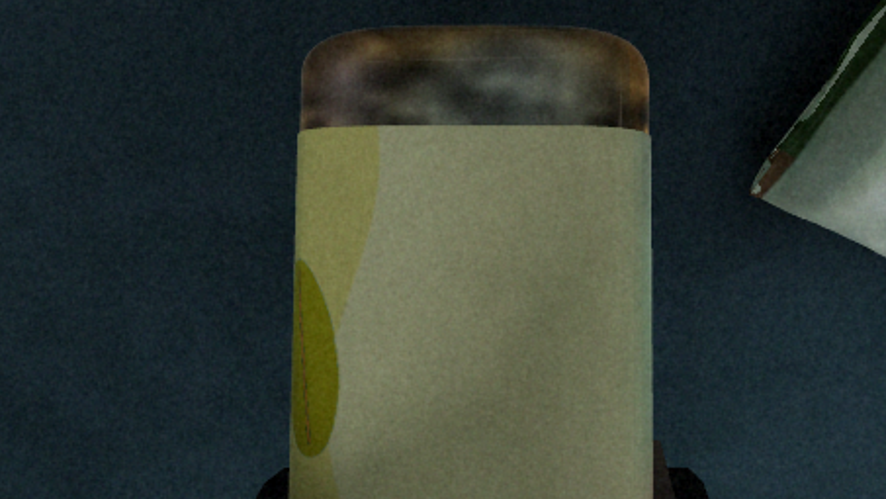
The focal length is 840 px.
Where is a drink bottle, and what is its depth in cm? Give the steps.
Location: (456, 253)
Edges: (291, 351), (650, 351)
Apparent span = 650 - 291 = 359 px
Physical span ≈ 5.5 cm
Depth = focal length * physical span / apparent span = 840 * 5.5 / 359 = 12.9 cm
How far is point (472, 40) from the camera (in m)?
0.128
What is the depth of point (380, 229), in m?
0.126
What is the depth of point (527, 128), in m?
0.126
